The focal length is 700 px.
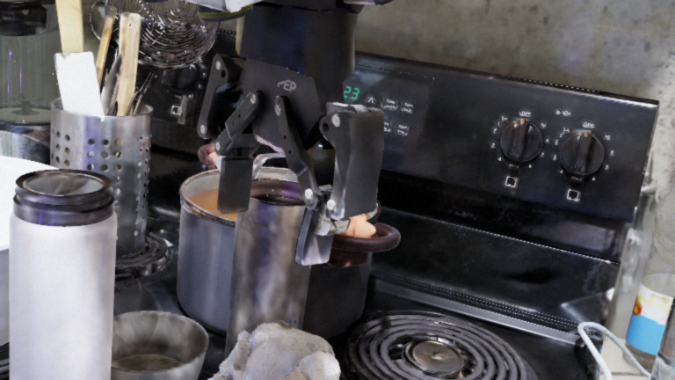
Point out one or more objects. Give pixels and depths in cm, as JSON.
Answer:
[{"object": "wire strainer", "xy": [152, 74], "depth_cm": 90.9}, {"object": "metal utensil", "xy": [112, 93], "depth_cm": 79.2}, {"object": "steel utensil holder", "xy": [141, 120], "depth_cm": 83.7}, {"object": "white bottle", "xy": [82, 223], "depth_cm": 47.6}]

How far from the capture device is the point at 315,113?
0.387 meters

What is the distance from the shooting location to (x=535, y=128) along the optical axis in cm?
82.1

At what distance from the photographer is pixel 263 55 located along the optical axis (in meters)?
0.382

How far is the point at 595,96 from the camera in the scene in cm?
81.7

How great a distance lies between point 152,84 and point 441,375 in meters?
0.578

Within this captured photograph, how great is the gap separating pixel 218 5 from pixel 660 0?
0.735 metres

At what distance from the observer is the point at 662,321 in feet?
2.780

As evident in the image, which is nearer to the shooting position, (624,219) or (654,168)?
(624,219)

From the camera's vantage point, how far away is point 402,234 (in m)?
0.923

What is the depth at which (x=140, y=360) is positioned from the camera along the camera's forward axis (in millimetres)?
683

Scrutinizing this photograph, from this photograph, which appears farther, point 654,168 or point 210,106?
point 654,168

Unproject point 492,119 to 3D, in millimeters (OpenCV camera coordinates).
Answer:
(188, -86, 848)

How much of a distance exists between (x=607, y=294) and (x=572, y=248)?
0.067m

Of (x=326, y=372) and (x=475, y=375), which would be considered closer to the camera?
(x=326, y=372)

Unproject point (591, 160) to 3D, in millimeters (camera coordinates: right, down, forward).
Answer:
(289, -34, 796)

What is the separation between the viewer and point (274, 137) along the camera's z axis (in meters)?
0.415

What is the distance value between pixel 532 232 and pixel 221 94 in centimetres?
54.2
